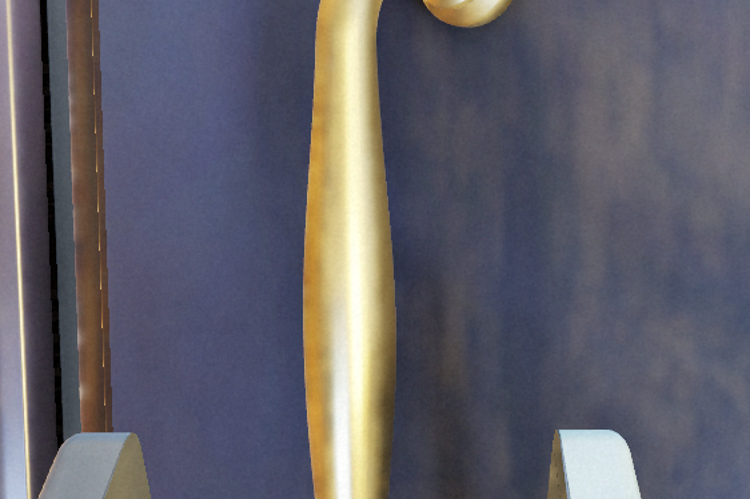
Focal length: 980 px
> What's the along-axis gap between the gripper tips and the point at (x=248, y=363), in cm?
The point at (x=248, y=363): 6.2 centimetres.
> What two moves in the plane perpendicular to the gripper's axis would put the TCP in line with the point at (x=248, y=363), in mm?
Move the gripper 23 millimetres to the left and 36 millimetres down.
